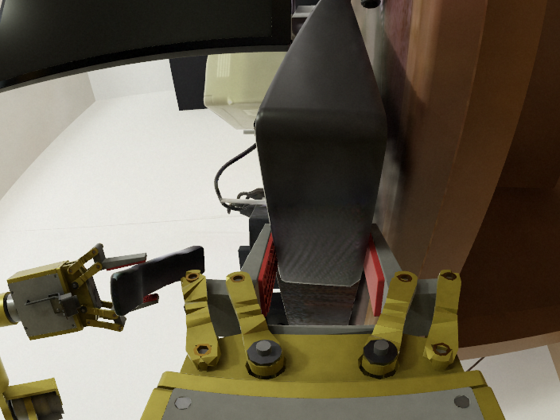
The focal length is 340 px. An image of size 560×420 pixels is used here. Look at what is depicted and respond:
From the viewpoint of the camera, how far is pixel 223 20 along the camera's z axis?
0.939 ft

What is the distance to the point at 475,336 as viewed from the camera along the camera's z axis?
460mm

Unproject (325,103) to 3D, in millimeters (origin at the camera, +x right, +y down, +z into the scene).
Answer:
(16, -39, 121)

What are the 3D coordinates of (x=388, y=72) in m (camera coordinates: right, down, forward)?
(0.077, -0.100, 0.225)

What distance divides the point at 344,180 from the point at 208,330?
2.98 inches

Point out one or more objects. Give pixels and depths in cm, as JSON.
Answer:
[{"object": "black handset", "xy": [133, 278], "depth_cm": 38.0}]

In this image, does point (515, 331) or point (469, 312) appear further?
point (469, 312)

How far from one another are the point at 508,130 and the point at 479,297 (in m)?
0.419

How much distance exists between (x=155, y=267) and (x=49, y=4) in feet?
1.196

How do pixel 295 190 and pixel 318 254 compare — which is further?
pixel 318 254

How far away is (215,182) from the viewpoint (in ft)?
2.011

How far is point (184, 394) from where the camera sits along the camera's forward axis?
0.079 meters

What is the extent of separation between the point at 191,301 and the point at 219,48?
250 mm

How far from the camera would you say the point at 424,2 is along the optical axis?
0.442ft

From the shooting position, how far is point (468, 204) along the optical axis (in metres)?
0.278

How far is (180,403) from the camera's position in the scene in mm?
76

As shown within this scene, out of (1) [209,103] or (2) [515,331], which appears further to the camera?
(1) [209,103]

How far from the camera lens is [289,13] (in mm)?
284
